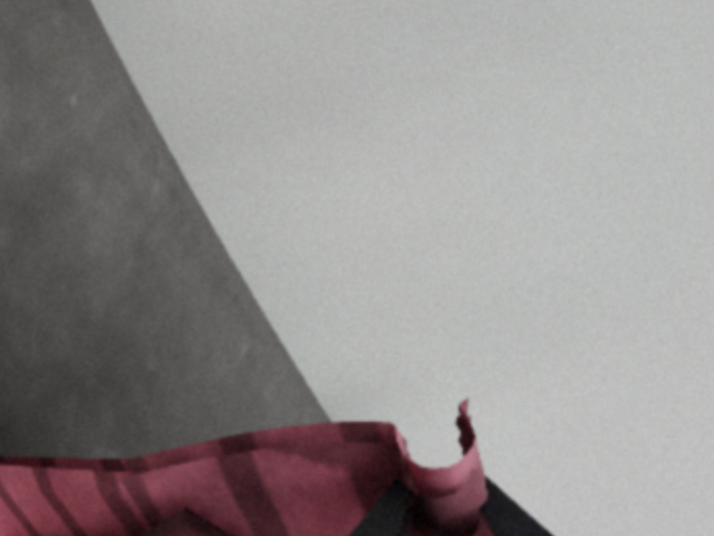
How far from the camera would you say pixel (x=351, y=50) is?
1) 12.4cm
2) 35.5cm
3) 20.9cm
2

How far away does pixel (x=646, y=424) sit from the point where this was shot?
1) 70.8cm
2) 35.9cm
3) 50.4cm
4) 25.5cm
3

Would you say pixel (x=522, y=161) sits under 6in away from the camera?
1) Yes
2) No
2

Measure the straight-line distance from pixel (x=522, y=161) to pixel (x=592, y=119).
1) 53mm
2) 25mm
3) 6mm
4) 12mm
1

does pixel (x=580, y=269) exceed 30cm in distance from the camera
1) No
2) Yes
2

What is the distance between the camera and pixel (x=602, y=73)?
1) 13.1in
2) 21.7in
1

